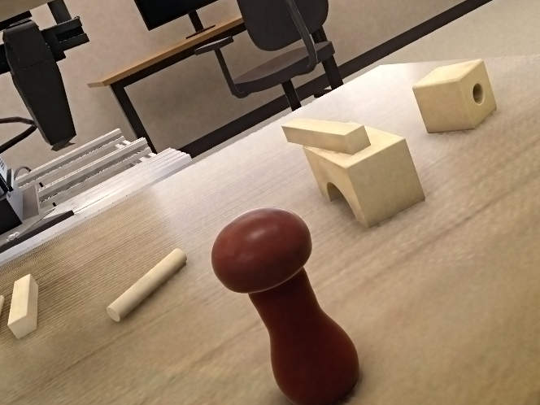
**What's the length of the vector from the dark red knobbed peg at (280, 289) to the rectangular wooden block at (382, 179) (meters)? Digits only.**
0.108

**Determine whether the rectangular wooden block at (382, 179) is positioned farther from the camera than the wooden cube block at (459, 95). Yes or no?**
No.

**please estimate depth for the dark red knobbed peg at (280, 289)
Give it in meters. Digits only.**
0.147

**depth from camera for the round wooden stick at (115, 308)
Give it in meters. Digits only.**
0.260

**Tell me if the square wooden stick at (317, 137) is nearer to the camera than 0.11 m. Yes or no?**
No.

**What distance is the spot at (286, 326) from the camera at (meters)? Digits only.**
0.151

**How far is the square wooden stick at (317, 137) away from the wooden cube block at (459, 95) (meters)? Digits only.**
0.083

